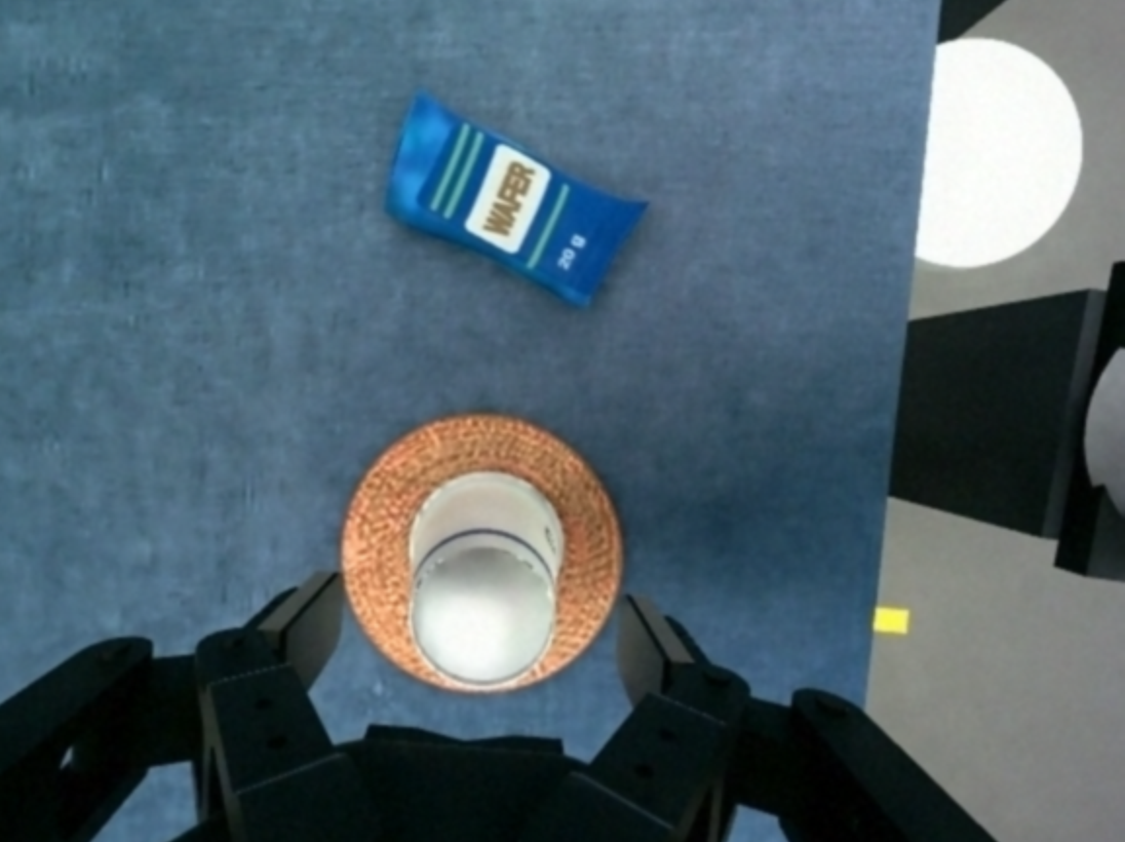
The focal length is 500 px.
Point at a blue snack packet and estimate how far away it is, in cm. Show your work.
Location: (492, 186)
Edges: (396, 148), (613, 255)
Size in the image = √((613 - 396)² + (255 - 148)²) = 242 px
Physical size ≈ 12.2 cm
Distance = focal length · physical size / size in the image = 500 · 12.2 / 242 = 25.2 cm
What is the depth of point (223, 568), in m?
0.285
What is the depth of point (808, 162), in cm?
26.9
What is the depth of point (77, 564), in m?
0.286
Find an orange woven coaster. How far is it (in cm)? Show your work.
Location: (583, 513)
Edges: (382, 455), (579, 652)
Size in the image = √((579 - 382)² + (652 - 455)²) = 279 px
Physical size ≈ 15.6 cm
Distance = focal length · physical size / size in the image = 500 · 15.6 / 279 = 28.0 cm
